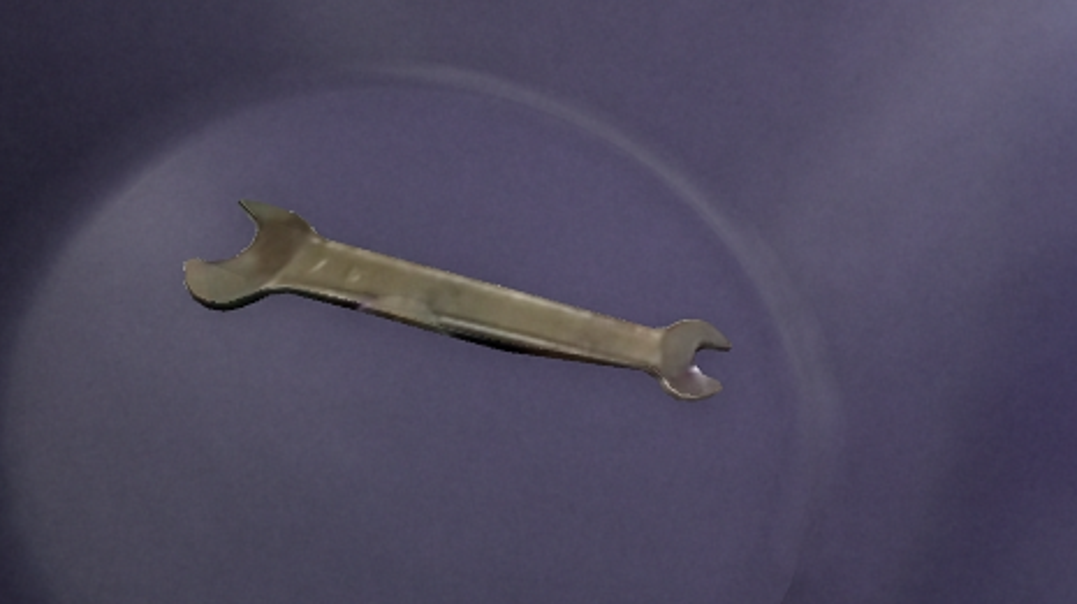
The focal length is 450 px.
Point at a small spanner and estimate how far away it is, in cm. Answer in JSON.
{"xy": [381, 288], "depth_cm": 10.1}
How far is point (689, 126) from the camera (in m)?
0.138
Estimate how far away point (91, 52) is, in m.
0.104
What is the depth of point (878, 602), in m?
0.066
